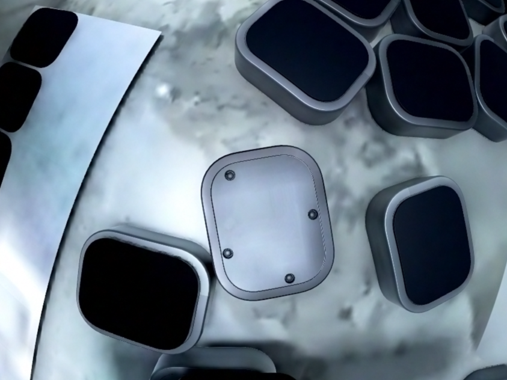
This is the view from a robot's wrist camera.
A grasp on the grey square case near x=278, y=225 requires a jaw opening of about 5.0 cm.
